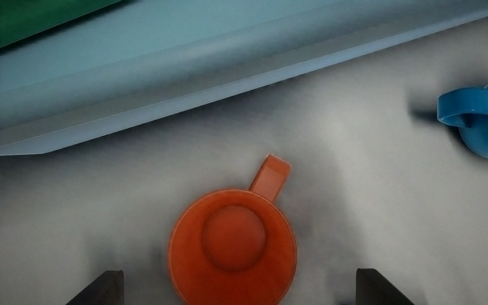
The Euclidean distance from the gripper fingertips to the orange mug at x=230, y=260 is four centimetres.
In the tool frame, point x=480, y=163's up/down displacement from the approach line is four centimetres up.
The Euclidean distance from the gripper fingertips to point x=247, y=133 is eight centimetres.
